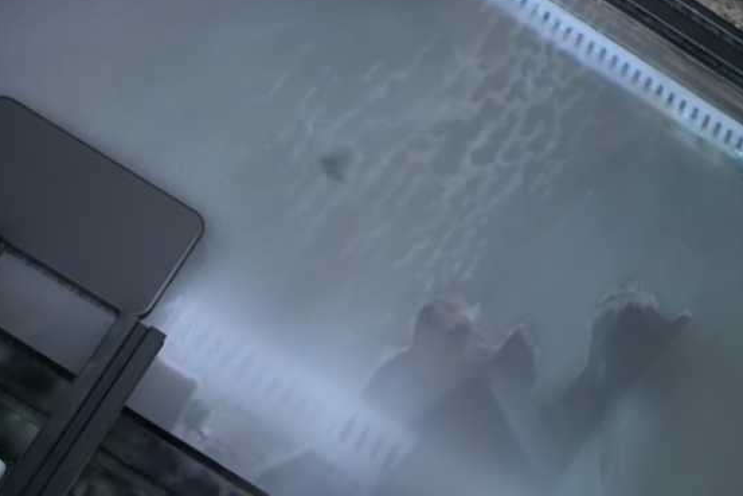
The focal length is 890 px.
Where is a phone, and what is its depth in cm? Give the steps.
Position in the image: (86, 229)
Endpoints: (29, 260), (97, 150)
Apparent size = √((97 - 29)² + (260 - 150)²) = 129 px
True size ≈ 8.2 cm
Depth = focal length × true size / apparent size = 890 × 8.2 / 129 = 56.6 cm
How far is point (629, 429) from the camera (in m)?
0.602
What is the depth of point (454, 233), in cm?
62.1
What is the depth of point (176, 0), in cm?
63.1
